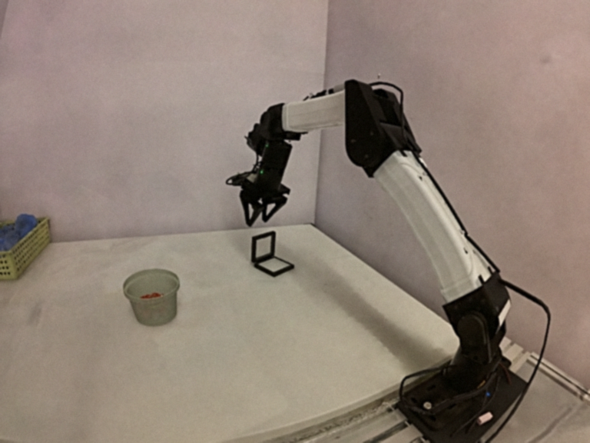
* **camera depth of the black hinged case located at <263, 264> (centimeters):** 67
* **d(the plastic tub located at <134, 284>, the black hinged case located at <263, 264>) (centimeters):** 31
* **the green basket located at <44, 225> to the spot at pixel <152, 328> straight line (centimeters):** 59
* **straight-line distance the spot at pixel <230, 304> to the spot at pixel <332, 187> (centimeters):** 57
